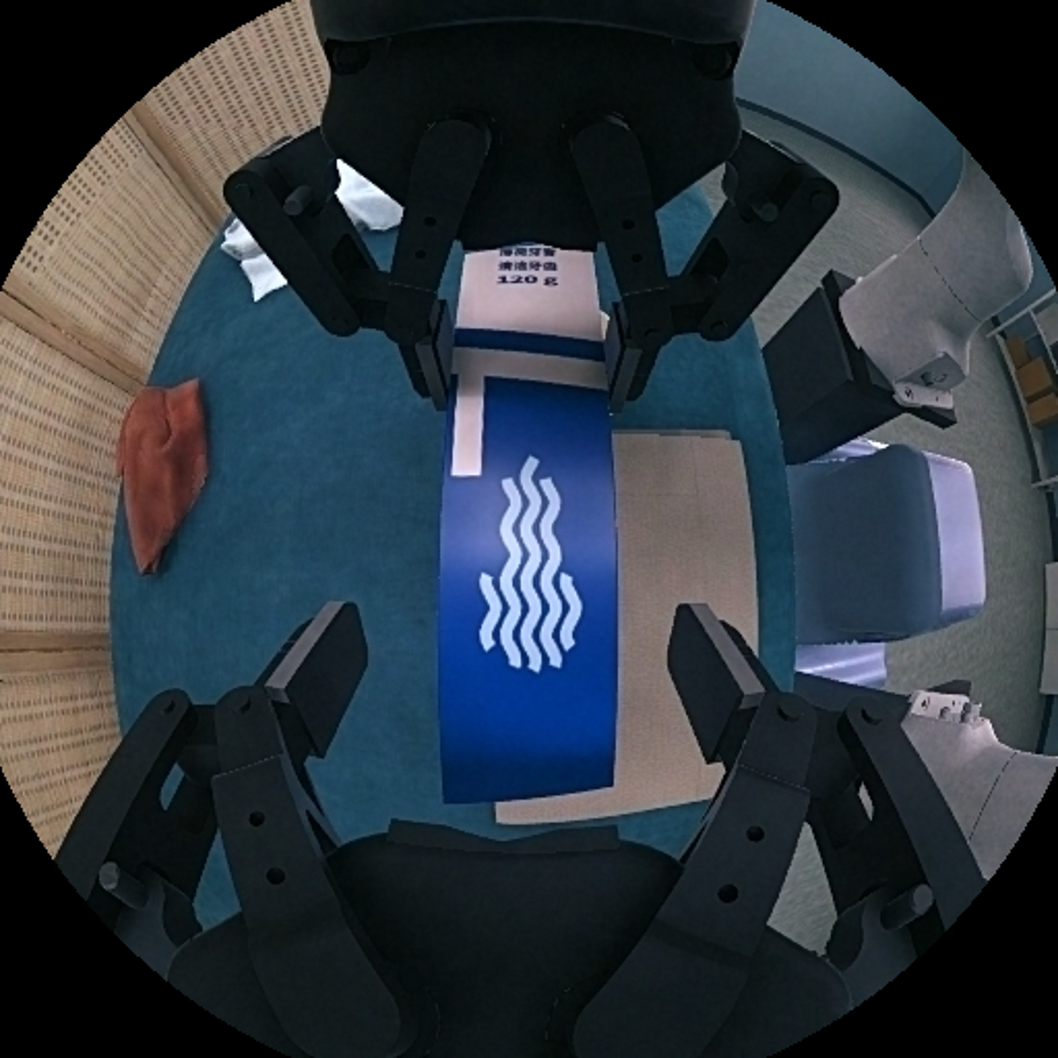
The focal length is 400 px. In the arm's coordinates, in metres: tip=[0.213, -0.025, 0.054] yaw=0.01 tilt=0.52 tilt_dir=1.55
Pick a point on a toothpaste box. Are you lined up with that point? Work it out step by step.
Toothpaste box: at (561, 598)
Where the gripper would land: (516, 621)
Error right in the image ~ 0.013 m
Error up in the image ~ 0.007 m
Image right, in the arm's axes = (cos(yaw), sin(yaw)) = (cos(0.01), sin(0.01)) = (1.000, 0.010)
Image up, in the arm's axes = (-sin(yaw), cos(yaw)) = (-0.010, 1.000)
Move = error right * image right + error up * image up = 0.013 * (1.000, 0.010) + 0.007 * (-0.010, 1.000) = (0.013, 0.007) m
Target = tip + move = (0.213, -0.025) + (0.013, 0.007) = (0.226, -0.018) m
Distance to move = sqrt(0.013**2 + 0.007**2) = 0.015 m
Lined up (within 0.02 m)? 0.015 < 0.02, so yes
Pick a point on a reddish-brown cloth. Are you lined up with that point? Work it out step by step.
Reddish-brown cloth: at (156, 449)
Where the gripper would land: (516, 621)
Error right in the image ~ -0.334 m
Error up in the image ~ 0.120 m
Image right, in the arm's axes = (cos(yaw), sin(yaw)) = (cos(0.01), sin(0.01)) = (1.000, 0.010)
Image up, in the arm's axes = (-sin(yaw), cos(yaw)) = (-0.010, 1.000)
Move = error right * image right + error up * image up = -0.334 * (1.000, 0.010) + 0.120 * (-0.010, 1.000) = (-0.335, 0.117) m
Target = tip + move = (0.213, -0.025) + (-0.335, 0.117) = (-0.122, 0.092) m
Distance to move = sqrt((-0.335)**2 + 0.117**2) = 0.355 m
Lined up (within 0.02 m)? 0.355 >= 0.02, so no
